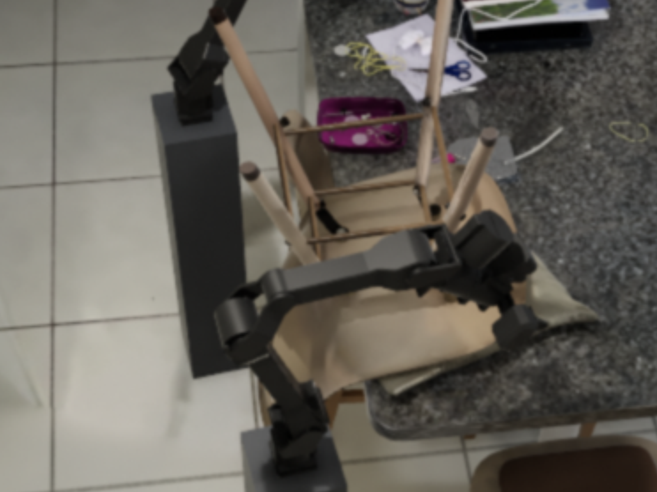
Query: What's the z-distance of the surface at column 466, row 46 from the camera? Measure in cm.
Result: 271
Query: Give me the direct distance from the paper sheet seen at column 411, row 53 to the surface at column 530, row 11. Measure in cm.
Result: 25
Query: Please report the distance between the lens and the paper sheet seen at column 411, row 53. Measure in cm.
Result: 271
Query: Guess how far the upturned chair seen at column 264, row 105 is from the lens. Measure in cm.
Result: 217
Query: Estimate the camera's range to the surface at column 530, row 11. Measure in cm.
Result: 267
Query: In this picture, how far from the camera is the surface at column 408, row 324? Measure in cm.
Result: 221
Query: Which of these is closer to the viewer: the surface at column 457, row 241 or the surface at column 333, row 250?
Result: surface at column 457, row 241
